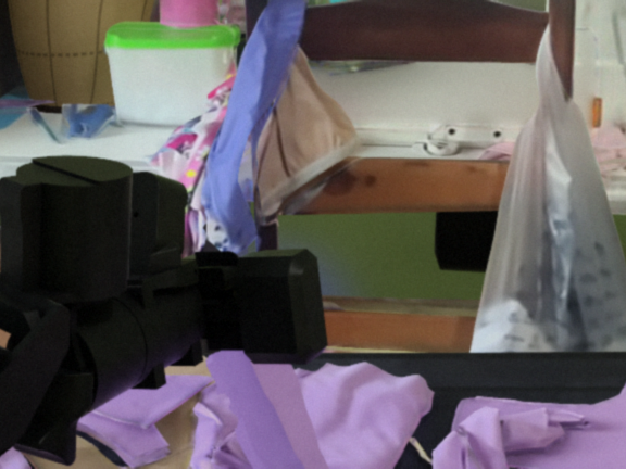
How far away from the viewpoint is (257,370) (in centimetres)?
81.7

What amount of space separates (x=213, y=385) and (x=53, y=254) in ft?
1.375

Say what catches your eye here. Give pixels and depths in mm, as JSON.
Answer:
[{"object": "crumpled purple offcut", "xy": [471, 451], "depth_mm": 946}]

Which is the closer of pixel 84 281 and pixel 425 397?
pixel 84 281

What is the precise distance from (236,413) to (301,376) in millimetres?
204

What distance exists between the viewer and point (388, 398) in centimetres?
100.2

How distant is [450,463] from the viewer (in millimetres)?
926

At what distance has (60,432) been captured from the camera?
635mm

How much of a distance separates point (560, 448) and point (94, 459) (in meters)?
0.345

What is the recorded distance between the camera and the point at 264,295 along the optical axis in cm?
70.1

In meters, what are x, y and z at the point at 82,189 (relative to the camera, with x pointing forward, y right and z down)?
(0.608, -0.110, -0.021)

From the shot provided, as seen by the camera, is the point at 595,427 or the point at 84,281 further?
the point at 595,427

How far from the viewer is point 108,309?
26.06 inches

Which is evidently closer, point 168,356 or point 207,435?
point 168,356

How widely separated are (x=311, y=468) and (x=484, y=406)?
0.248m

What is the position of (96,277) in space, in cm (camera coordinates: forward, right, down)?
(62.3, -10.5, 2.1)

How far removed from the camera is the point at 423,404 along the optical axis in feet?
3.312

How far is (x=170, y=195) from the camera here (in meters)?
0.708
